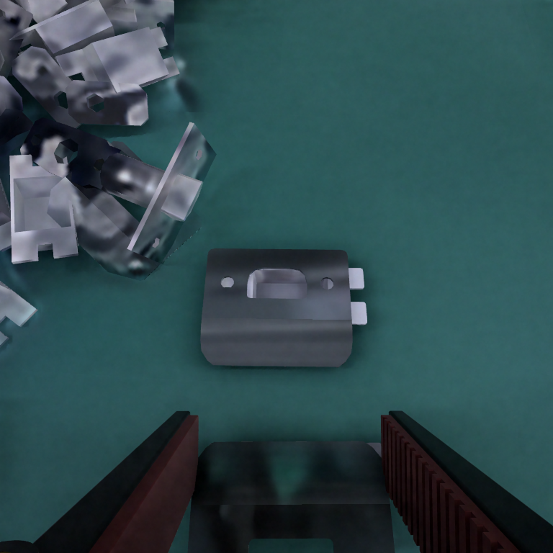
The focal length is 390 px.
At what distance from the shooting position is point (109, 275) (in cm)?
18.1

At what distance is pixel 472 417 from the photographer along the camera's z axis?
0.156 metres

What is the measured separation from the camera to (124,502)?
7.2 centimetres

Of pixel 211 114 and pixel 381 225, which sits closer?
pixel 381 225

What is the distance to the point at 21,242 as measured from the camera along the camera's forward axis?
164 millimetres

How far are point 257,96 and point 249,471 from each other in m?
0.196

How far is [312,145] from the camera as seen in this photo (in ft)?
0.693

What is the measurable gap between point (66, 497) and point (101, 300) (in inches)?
3.07

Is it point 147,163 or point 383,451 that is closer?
point 383,451

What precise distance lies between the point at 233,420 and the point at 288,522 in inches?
1.90

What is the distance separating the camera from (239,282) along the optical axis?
0.528 ft

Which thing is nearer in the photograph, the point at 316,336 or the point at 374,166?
the point at 316,336

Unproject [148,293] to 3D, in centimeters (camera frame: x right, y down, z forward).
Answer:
(-5.8, 0.8, 17.8)

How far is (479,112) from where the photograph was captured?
220 mm

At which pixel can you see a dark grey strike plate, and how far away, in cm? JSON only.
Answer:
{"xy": [253, 494], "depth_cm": 11.8}

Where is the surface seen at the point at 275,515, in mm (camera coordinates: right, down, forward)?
(0, 71, 116)

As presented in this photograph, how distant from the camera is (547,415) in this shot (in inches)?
6.15

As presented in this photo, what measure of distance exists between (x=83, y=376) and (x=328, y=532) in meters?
0.113
